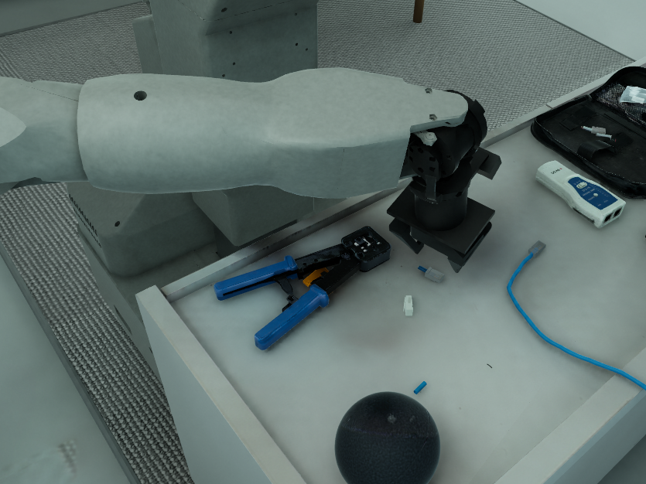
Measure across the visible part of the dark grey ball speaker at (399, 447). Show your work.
Real size ≈ 9.5 cm
Edge pixels: (334, 447), (440, 447)
Size in the image = 440 − 334 = 106 px
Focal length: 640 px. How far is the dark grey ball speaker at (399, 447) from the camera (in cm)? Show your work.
Depth = focal length × real size ÷ size in the image = 640 × 9.5 ÷ 106 = 57.4 cm
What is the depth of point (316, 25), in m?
0.916
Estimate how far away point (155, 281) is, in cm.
118.6
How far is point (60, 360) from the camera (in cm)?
133.3
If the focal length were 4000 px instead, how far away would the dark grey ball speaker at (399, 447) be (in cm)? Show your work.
Depth = focal length × real size ÷ size in the image = 4000 × 9.5 ÷ 106 = 358.5 cm
